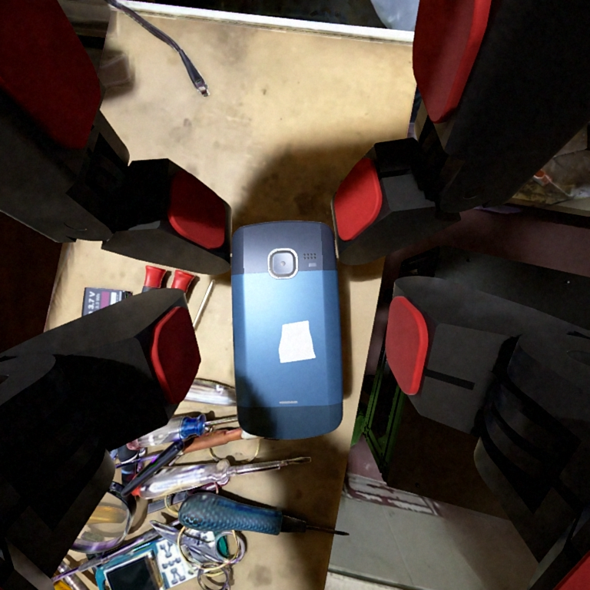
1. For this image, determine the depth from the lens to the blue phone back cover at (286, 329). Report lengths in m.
I'd say 0.113 m.
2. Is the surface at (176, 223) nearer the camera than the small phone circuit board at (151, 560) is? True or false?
True.
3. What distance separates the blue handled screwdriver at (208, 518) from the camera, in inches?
I'd estimate 6.4 in.
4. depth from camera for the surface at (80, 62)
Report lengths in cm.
Maybe 6.2 cm.
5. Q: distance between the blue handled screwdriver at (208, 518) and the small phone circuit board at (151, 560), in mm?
It comes to 71 mm.
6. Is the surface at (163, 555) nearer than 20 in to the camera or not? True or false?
True.
